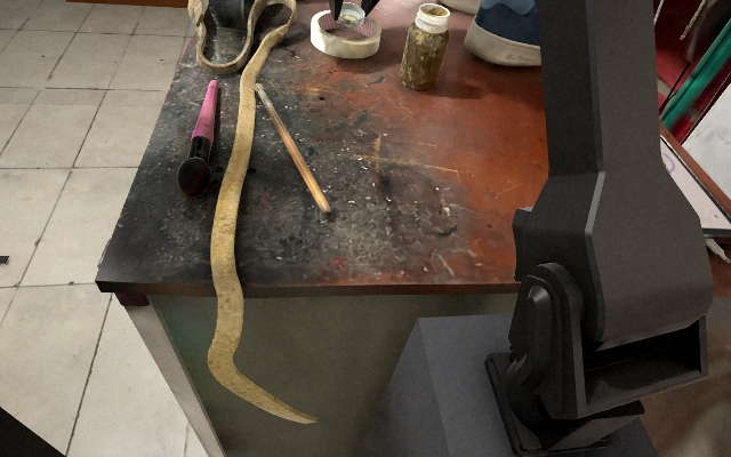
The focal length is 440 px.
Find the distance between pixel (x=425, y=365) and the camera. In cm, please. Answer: The picture puts pixel (x=425, y=365) at a depth of 31.3 centimeters.
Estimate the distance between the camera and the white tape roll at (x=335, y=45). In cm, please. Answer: Relative to the camera, the white tape roll at (x=335, y=45) sits at a depth of 55.8 centimeters.
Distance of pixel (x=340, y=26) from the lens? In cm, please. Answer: The distance between the camera and pixel (x=340, y=26) comes out to 62.3 centimeters.
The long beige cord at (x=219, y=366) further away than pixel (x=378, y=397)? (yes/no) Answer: no
